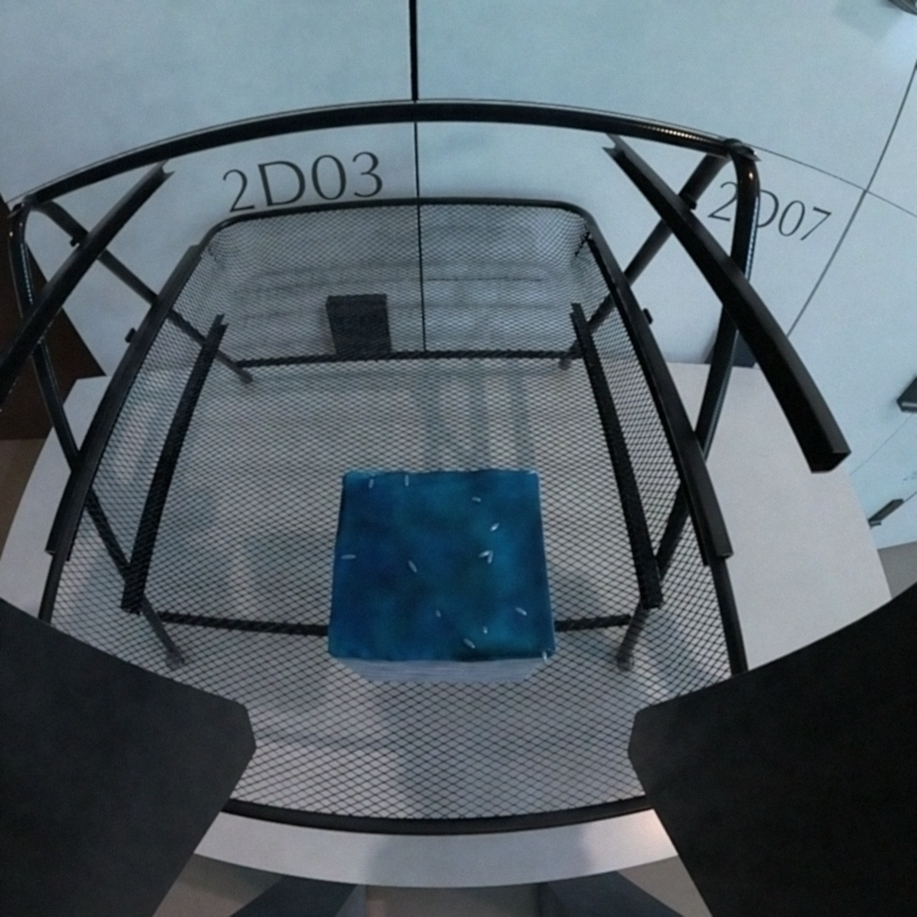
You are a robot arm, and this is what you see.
Aligning the claw with the blue cube in the gripper's own frame takes 1 centimeter to the left and 2 centimeters up.
According to the wrist camera, the black mesh rack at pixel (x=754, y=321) sits relative to the claw's center line at 9 centimeters up.
Before approaching the spot at pixel (x=244, y=784), the arm must first move 13 centimeters to the left and 16 centimeters down.
Horizontally, the black mesh rack is offset from the gripper to the right.
The spot at pixel (x=678, y=294) lies roughly 41 centimeters from the fingertips.
To line the gripper up with the spot at pixel (x=66, y=287), it needs to move 17 centimeters to the left.
The blue cube lies ahead of the gripper tips, along the gripper axis, by 5 centimeters.
